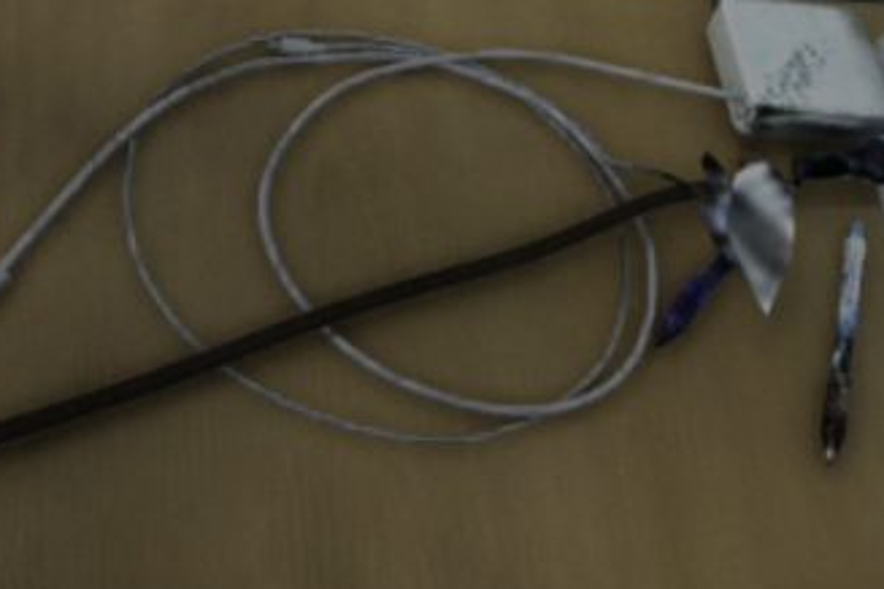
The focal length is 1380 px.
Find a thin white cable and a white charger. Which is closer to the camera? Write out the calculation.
Thin white cable: at (282, 47), depth: about 64.3 cm
White charger: at (836, 71), depth: about 71.2 cm
Compare the depths: 64.3 < 71.2
Closer: thin white cable
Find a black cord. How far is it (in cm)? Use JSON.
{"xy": [474, 268], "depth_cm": 59.6}
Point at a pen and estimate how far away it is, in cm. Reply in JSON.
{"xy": [836, 433], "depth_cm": 60.8}
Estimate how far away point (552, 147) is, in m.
0.670
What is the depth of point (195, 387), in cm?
53.8
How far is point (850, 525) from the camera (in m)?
0.594
